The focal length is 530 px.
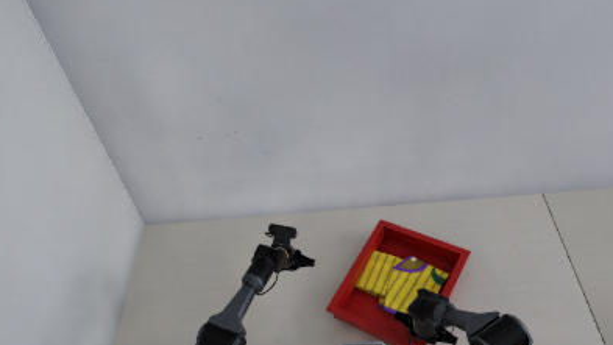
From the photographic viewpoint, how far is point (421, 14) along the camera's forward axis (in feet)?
4.514

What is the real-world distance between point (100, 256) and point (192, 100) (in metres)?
0.565

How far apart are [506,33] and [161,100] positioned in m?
0.934

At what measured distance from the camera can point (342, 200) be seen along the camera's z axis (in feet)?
6.194

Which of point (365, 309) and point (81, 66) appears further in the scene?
point (365, 309)

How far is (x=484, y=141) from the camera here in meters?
1.699

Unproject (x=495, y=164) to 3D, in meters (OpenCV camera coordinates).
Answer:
(0.583, -0.022, 1.775)

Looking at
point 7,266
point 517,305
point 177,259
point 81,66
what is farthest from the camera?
point 177,259

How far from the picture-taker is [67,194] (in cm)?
142.2

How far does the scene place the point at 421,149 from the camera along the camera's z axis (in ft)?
5.628

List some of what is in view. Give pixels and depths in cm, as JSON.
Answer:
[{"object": "tub", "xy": [367, 319], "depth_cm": 162.0}]

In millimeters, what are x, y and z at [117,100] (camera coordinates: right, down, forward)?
(-558, -213, 1530)

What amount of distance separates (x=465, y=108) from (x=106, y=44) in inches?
40.04

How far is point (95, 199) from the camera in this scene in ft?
5.214

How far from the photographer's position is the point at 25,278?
119.7cm

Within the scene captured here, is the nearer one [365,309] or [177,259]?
[365,309]

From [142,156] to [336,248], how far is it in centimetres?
71.1

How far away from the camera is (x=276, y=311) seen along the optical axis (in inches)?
65.75
